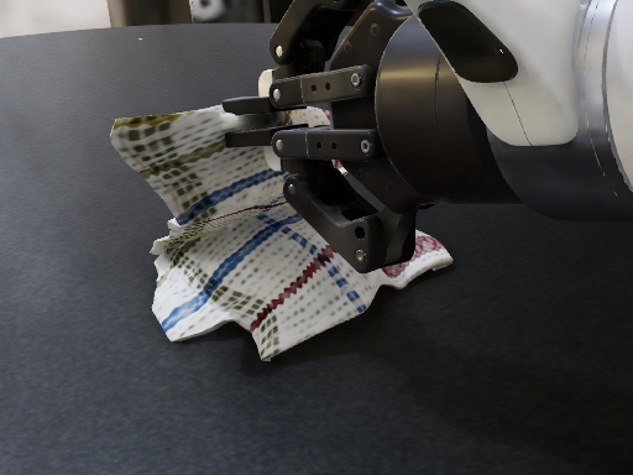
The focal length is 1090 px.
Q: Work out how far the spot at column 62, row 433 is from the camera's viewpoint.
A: ~465 millimetres
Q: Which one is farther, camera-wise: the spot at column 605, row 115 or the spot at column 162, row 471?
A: the spot at column 162, row 471
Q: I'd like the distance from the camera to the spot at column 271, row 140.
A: ~475 millimetres
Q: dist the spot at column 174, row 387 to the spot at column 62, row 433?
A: ~52 millimetres
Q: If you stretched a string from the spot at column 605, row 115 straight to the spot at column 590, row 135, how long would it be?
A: ~8 millimetres
